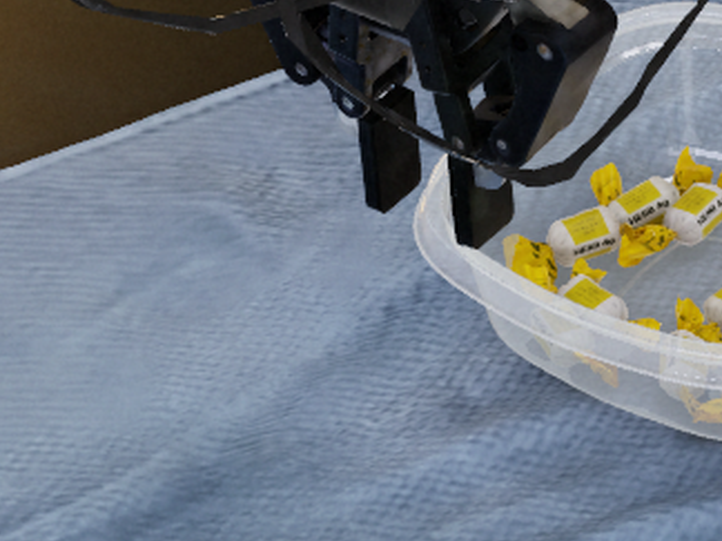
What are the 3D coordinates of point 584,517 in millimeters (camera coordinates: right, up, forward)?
(72, -80, 1502)

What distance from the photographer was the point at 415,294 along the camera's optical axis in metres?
1.60

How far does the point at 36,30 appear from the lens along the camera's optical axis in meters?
1.75

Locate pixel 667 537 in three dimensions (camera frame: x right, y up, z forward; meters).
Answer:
(0.097, -0.085, 1.488)

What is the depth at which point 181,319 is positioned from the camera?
1.60 metres

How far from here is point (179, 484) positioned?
4.999 ft

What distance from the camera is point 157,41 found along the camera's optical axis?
1.74 metres

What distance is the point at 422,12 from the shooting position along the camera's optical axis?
4.644ft

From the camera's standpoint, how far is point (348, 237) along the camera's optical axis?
1.63 metres

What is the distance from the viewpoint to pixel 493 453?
1.53 metres

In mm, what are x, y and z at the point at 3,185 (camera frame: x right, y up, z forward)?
(-128, 30, 1664)

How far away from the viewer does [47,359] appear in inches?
62.39
